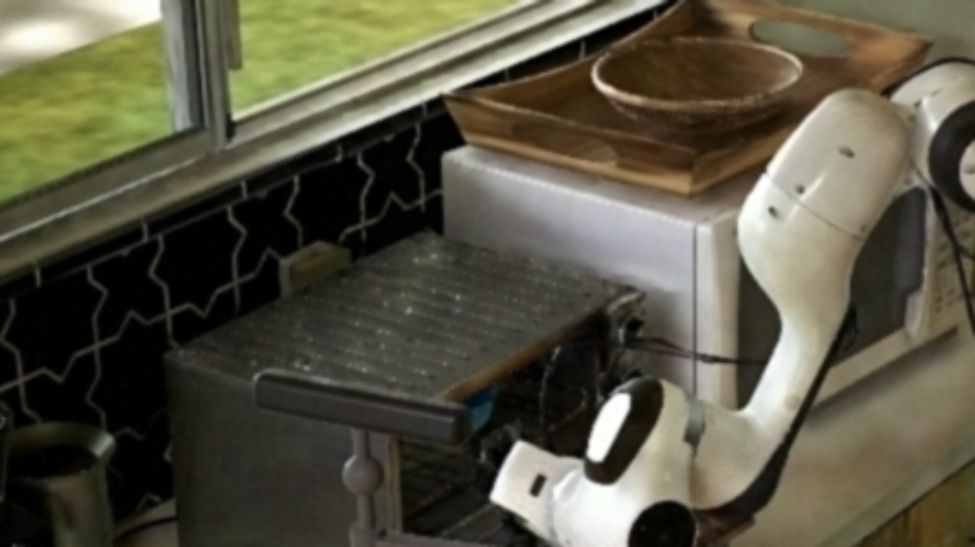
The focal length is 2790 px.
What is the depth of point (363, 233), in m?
3.27
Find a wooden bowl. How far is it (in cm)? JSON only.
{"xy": [721, 102], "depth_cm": 315.8}
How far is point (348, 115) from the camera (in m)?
3.26
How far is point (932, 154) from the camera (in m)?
2.43
